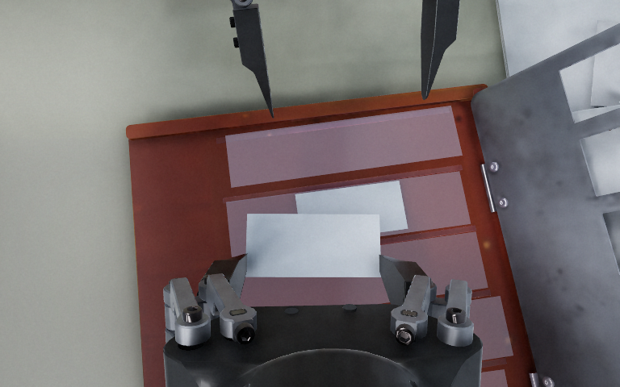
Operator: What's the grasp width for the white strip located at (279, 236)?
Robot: Around 3.5 centimetres
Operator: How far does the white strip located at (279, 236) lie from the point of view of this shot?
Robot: Around 22.8 centimetres
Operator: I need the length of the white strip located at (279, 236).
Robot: Around 7.6 centimetres
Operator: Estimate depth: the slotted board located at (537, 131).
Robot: Around 26.0 centimetres
